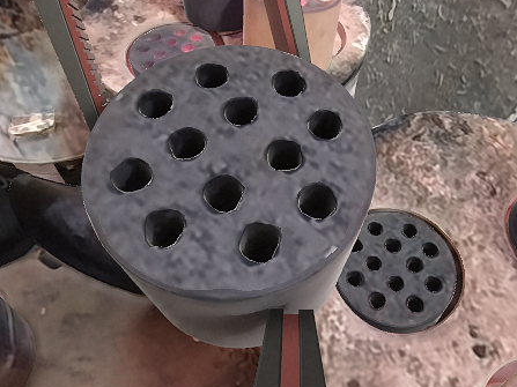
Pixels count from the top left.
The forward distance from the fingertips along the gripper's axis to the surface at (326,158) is 2.6cm.
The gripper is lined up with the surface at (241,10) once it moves 6.2cm to the left and 11.0cm up.
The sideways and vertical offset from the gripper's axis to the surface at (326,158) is 1.2cm to the right and 5.4cm up.
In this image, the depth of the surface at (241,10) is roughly 52.3cm.
